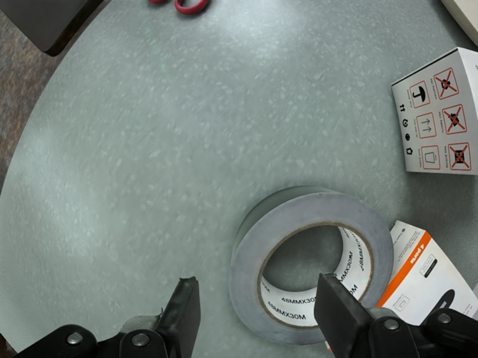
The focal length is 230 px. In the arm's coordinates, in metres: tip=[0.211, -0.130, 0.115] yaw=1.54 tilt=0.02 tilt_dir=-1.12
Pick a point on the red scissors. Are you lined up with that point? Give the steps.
Red scissors: at (177, 3)
Where the gripper would land: (254, 262)
Offset right in the picture ~ -0.067 m
Offset up in the picture ~ 0.211 m
Picture right, in the arm's axes = (cos(yaw), sin(yaw)) = (cos(1.54), sin(1.54)) = (0.031, 1.000)
Picture up, in the arm's axes = (-sin(yaw), cos(yaw)) = (-1.000, 0.031)
Move = offset right * picture right + offset up * picture up = -0.067 * (0.031, 1.000) + 0.211 * (-1.000, 0.031) = (-0.213, -0.060) m
New position = tip + move = (0.211, -0.130) + (-0.213, -0.060) = (-0.002, -0.190) m
Length of the move = sqrt((-0.213)**2 + (-0.060)**2) = 0.221 m
Lined up (within 0.02 m)? 0.221 >= 0.02, so no
